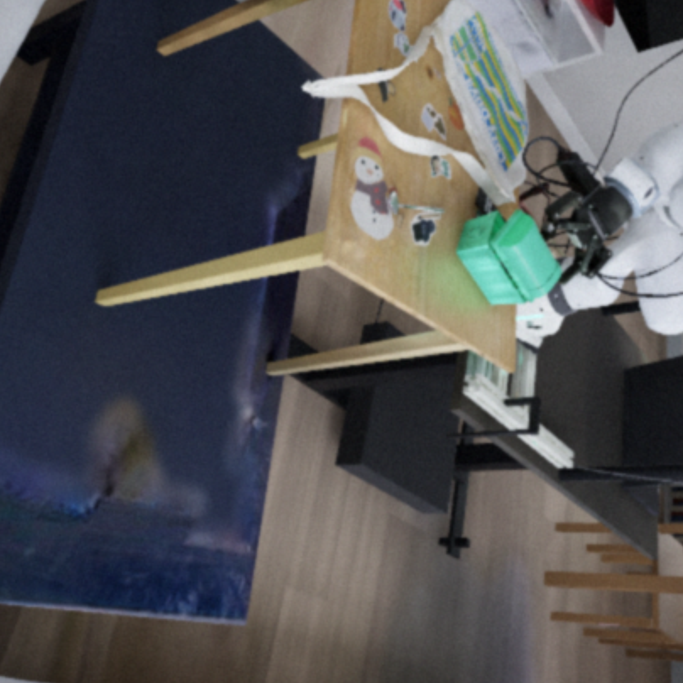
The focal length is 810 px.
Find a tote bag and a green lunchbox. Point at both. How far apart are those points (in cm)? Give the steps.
Tote bag: at (501, 141), depth ≈ 145.5 cm
Green lunchbox: at (474, 245), depth ≈ 123.0 cm
Difference in the image plane ≈ 19.9 cm
Depth difference = 145.5 - 123.0 = 22.5 cm
Straight-line distance = √(difference in the image plane² + depth difference²) = √(19.9² + 22.5²) = 30.0 cm
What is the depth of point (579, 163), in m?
1.368
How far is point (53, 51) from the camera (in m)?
1.664
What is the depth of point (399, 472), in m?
2.357
